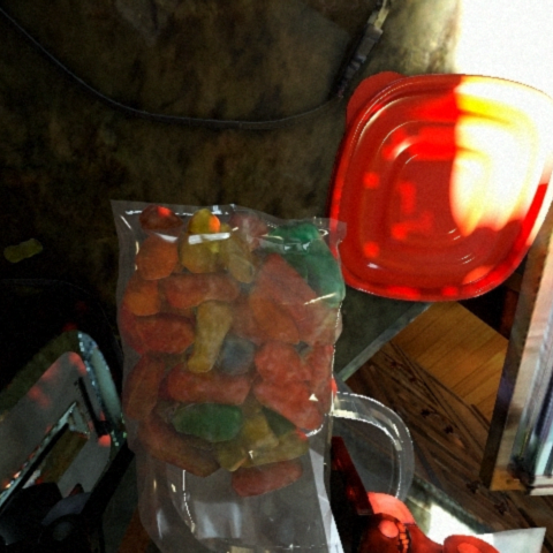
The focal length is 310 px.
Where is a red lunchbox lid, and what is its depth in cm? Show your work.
Position in the image: (484, 189)
Edge pixels: (421, 300), (466, 73)
Size in the image = √((466 - 421)² + (300 - 73)²) = 231 px
Actual size ≈ 15.8 cm
Distance from the camera = focal length · actual size / size in the image = 310 · 15.8 / 231 = 21.2 cm
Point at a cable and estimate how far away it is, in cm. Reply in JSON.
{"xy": [368, 32], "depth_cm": 18.1}
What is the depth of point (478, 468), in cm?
63.8
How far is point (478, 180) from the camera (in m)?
0.23
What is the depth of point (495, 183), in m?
0.23
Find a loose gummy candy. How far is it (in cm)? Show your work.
Position in the image: (31, 244)
Edge pixels: (5, 256), (41, 244)
Size in the image = √((41 - 5)² + (256 - 244)²) = 38 px
Actual size ≈ 3.1 cm
Distance from the camera = focal length · actual size / size in the image = 310 · 3.1 / 38 = 25.3 cm
